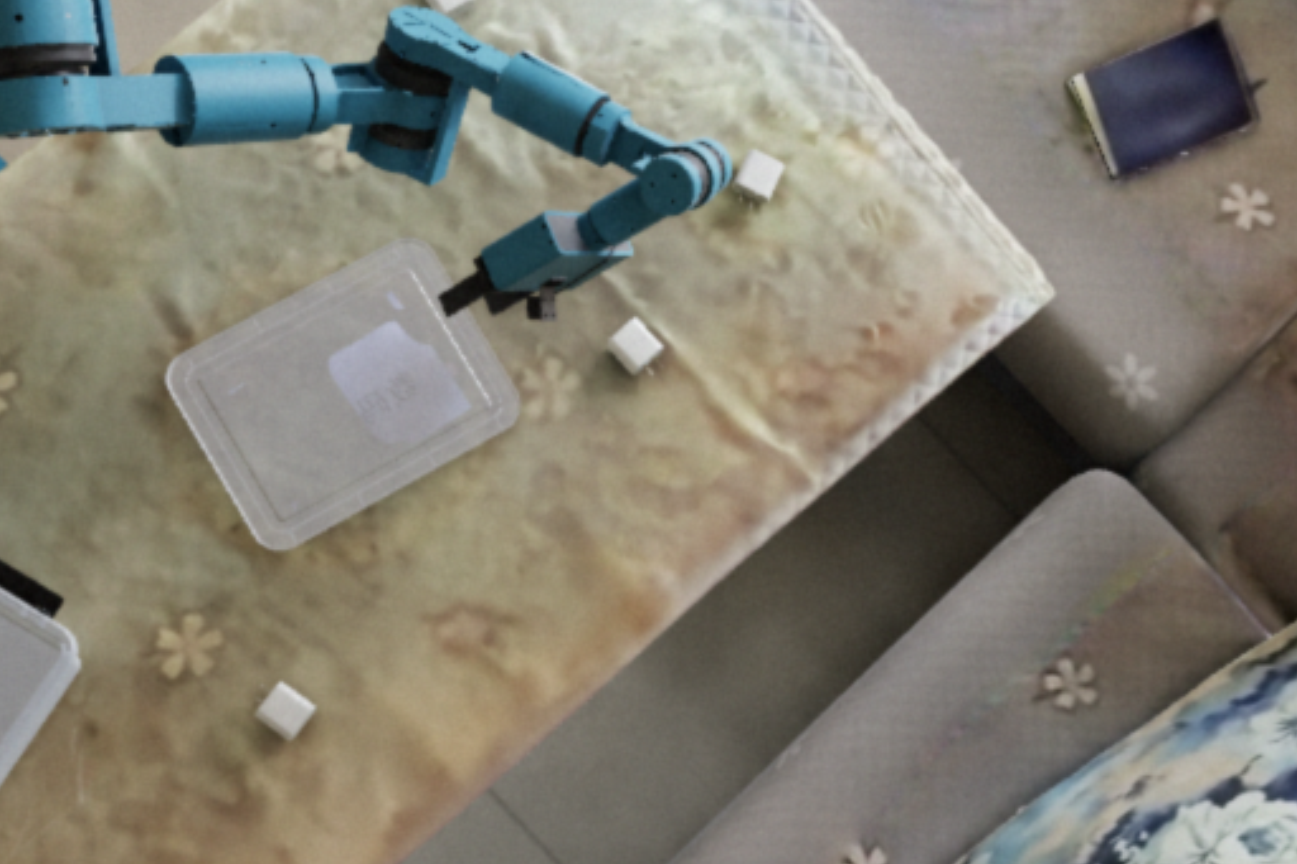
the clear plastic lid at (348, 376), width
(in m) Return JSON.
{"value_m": 0.30}
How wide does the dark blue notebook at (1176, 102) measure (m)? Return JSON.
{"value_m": 0.14}
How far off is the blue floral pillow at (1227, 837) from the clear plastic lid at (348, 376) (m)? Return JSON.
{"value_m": 1.06}
